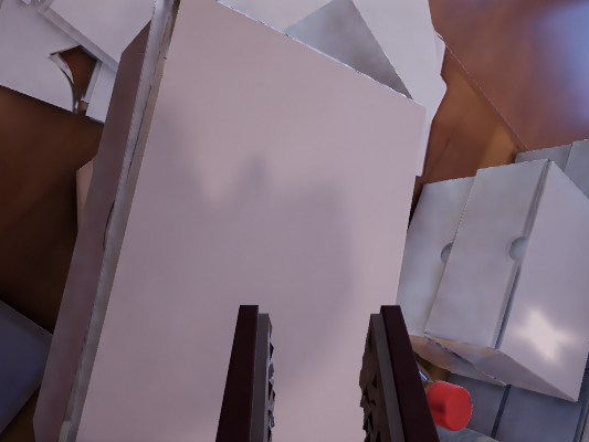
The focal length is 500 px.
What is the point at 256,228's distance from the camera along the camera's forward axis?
0.18 metres

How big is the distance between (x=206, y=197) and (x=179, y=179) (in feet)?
0.04

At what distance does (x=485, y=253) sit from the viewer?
0.40 m

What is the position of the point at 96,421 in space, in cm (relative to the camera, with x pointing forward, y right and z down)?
(14.7, -5.8, 5.9)

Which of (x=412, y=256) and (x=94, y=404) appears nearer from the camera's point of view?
(x=94, y=404)

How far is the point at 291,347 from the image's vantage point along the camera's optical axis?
0.604 ft

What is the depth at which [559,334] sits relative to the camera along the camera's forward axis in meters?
0.40

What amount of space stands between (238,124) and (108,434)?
0.11m

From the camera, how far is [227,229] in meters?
0.17

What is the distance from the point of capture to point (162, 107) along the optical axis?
159 mm

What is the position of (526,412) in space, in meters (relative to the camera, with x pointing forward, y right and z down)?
(0.450, 0.208, 0.172)

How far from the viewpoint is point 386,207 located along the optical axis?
21.2cm

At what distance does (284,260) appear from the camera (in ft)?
0.60

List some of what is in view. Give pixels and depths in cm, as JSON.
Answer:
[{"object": "flat sheet", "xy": [17, 50], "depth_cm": 32.4}]

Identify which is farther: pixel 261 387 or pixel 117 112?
pixel 117 112

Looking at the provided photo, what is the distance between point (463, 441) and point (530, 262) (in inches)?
5.74

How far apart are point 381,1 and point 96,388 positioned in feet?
1.50

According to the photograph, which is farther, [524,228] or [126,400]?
[524,228]
